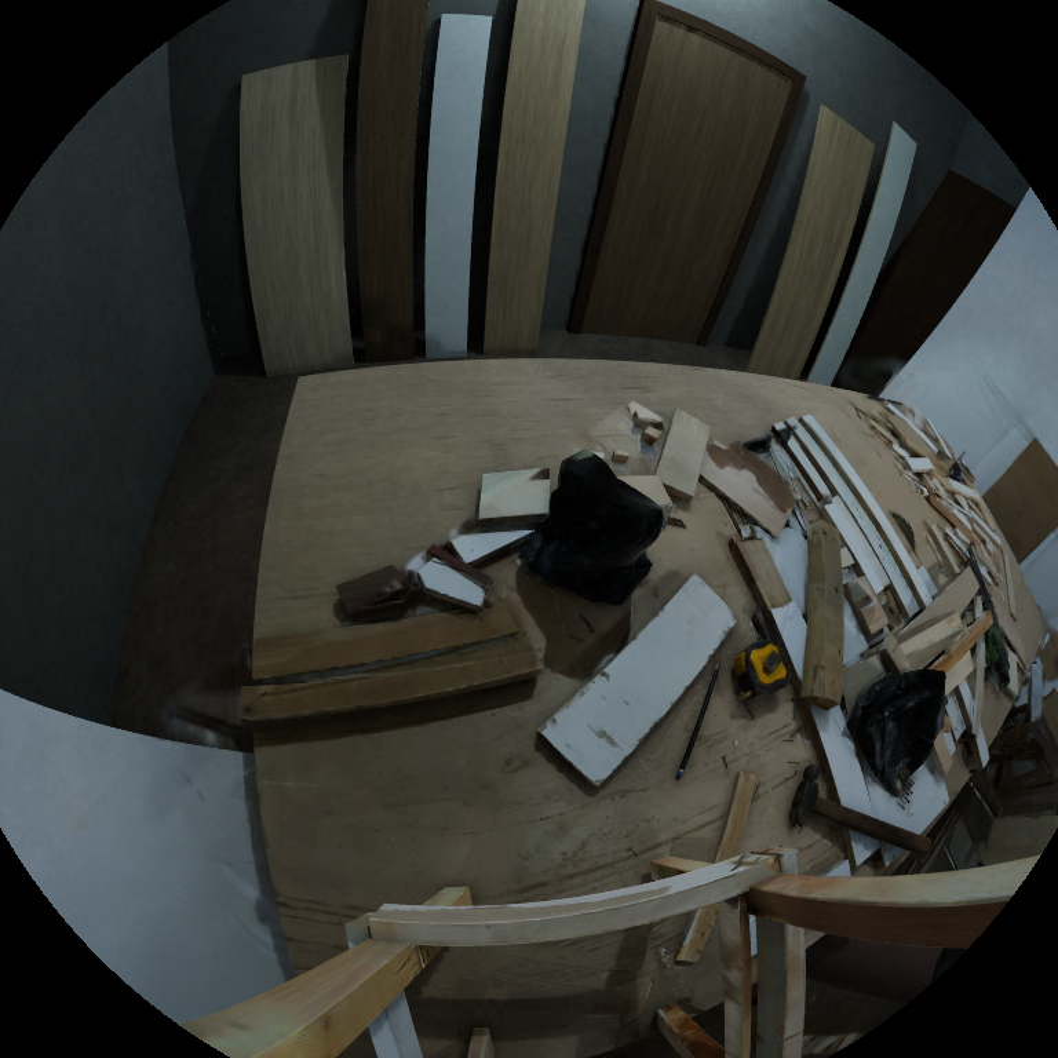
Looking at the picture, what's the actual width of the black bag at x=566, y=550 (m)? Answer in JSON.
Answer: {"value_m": 0.16}
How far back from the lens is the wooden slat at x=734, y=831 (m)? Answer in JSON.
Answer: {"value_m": 0.38}
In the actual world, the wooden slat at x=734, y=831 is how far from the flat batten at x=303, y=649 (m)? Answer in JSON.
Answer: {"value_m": 0.59}
